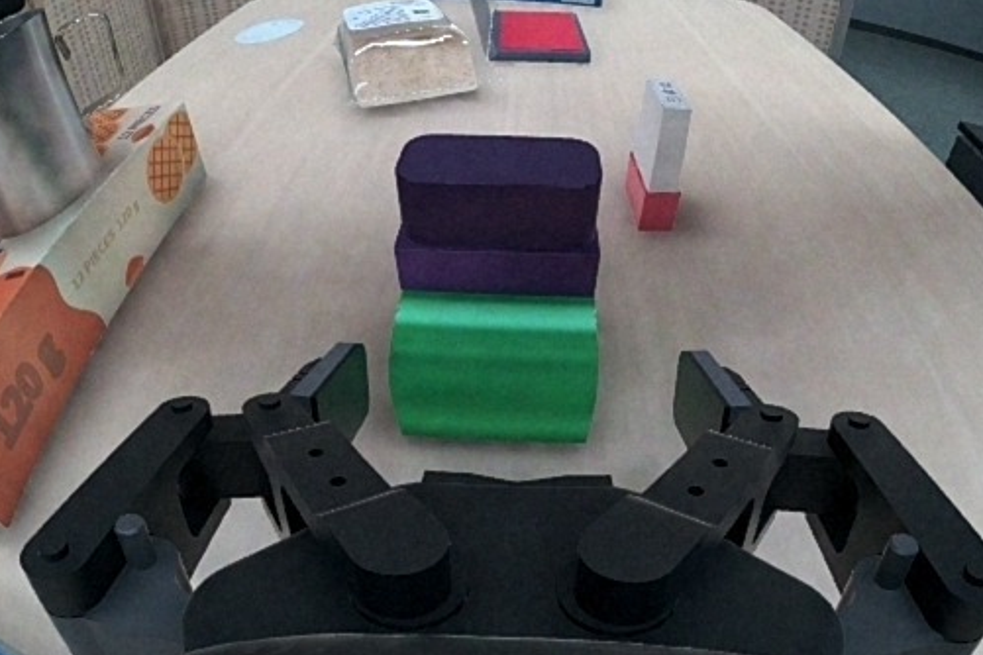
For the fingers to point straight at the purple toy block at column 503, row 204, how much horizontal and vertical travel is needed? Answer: left: 0.2 inches / up: 1.8 inches
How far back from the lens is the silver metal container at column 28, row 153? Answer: 6.2 inches
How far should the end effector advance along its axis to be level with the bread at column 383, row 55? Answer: 8.3 inches
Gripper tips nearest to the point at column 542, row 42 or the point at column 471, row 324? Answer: the point at column 471, row 324
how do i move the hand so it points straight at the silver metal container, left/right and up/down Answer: left: 7.8 inches / up: 2.8 inches
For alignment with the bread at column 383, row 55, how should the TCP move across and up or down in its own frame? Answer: left: 3.7 inches / up: 4.9 inches
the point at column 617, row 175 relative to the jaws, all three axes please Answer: right: 2.0 inches / up: 1.8 inches / forward: 6.3 inches
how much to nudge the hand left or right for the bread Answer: left: 3.7 inches
